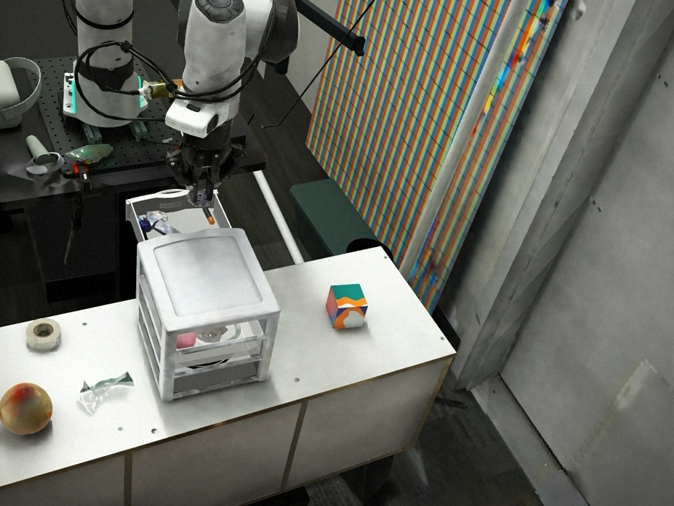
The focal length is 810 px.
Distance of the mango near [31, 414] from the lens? It's about 1.17 m away.
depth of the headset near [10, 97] Somewhere near 1.75 m.
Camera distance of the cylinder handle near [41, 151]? 1.72 m, roughly.
